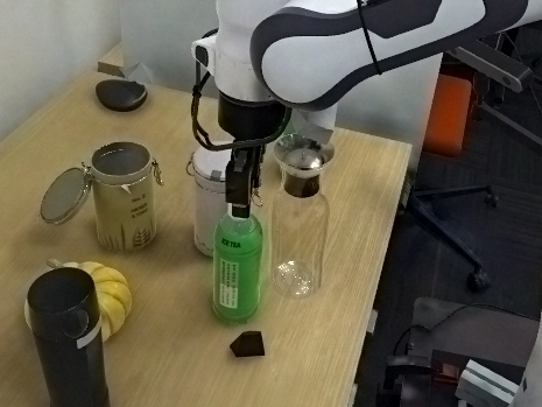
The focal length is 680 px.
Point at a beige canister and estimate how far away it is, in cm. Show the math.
Position in the image: (127, 213)
Opposite edges: (62, 173), (154, 208)
Size in pixels = √((154 - 62)² + (208 - 173)²) = 98 px
True size ≈ 14.6 cm
Depth = focal length × true size / size in pixels = 680 × 14.6 / 98 = 101.3 cm
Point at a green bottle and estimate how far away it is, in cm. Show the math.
Position in the image: (234, 301)
Opposite edges: (213, 267), (260, 267)
Size in pixels = 260 - 213 = 47 px
True size ≈ 6.4 cm
Depth = focal length × true size / size in pixels = 680 × 6.4 / 47 = 92.6 cm
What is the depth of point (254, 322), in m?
0.977
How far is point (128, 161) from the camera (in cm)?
105.9
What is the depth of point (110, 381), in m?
0.871
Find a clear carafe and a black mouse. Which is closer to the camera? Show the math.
Clear carafe: at (296, 205), depth ≈ 92.6 cm
Black mouse: at (111, 91), depth ≈ 136.2 cm
Depths: 92.6 < 136.2
Closer: clear carafe
